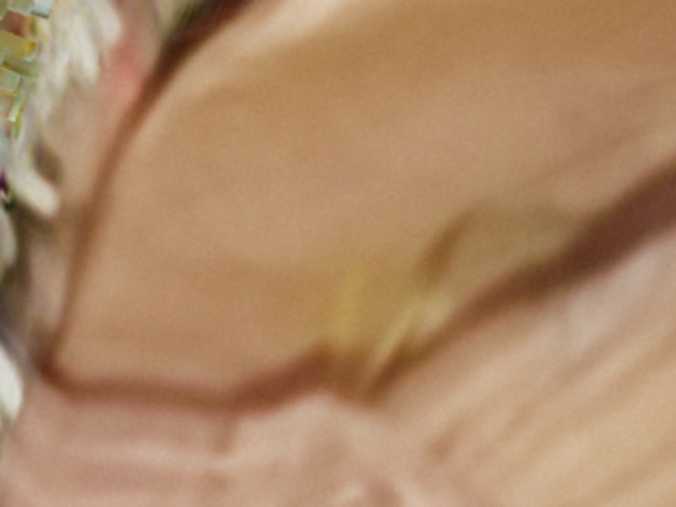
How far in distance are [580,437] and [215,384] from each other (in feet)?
0.251

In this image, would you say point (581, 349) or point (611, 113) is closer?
point (581, 349)

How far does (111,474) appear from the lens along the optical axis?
2.226ft

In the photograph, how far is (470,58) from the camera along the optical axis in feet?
2.280

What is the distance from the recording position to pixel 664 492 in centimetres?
66.8

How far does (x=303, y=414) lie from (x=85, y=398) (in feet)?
0.149

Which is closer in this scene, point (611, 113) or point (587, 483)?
point (587, 483)

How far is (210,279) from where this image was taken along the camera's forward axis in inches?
27.70

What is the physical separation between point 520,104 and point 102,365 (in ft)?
0.342

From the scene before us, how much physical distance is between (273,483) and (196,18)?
9.9 cm

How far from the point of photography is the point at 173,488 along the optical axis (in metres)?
0.678

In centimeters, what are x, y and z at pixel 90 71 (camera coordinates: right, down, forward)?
(-5.3, -3.9, 71.7)

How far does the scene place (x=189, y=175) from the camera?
70.6cm

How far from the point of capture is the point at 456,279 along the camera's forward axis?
0.708 metres

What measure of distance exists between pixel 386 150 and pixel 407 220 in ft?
0.055

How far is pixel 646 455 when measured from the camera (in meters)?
0.667

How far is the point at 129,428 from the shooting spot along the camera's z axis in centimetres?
68.4

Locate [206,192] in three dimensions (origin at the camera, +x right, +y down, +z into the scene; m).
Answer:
(-0.027, -0.013, 0.707)

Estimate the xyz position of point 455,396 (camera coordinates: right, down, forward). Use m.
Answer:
(0.024, 0.029, 0.681)

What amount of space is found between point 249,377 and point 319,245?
0.035m

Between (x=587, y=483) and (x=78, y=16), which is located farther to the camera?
(x=78, y=16)
